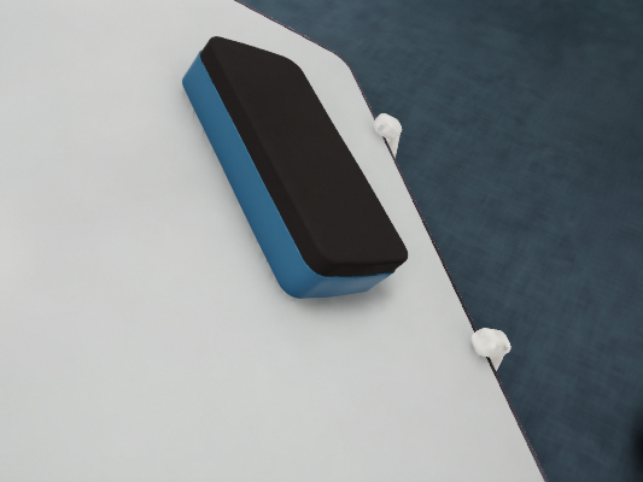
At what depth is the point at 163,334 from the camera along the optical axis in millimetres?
170

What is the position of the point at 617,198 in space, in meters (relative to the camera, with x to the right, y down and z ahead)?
(0.184, -0.027, 0.386)

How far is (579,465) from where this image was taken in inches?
11.62

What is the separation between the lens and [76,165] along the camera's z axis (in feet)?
0.612

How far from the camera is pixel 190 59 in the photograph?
0.268m

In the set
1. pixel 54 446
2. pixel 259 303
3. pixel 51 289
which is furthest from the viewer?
pixel 259 303

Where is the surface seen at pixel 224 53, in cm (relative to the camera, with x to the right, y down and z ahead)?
(-3.8, -7.3, 23.8)

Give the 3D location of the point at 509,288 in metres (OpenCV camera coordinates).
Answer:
(0.106, 0.027, 0.349)

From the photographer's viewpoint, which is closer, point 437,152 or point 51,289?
point 51,289

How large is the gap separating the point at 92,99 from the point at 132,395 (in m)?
0.109

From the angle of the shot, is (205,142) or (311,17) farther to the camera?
(311,17)

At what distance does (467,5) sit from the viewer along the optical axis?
0.494 m

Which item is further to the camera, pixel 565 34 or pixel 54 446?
pixel 565 34

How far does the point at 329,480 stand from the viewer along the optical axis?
17.8 centimetres

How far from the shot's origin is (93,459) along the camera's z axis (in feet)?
0.449

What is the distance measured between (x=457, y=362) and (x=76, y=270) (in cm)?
16.4

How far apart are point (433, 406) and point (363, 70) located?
0.287 m

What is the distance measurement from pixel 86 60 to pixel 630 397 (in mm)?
297

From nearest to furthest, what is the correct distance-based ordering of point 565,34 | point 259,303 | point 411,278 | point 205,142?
point 259,303 < point 205,142 < point 411,278 < point 565,34

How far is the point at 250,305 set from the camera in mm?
200

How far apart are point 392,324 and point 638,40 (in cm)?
36.1

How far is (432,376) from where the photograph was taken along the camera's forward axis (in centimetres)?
24.3
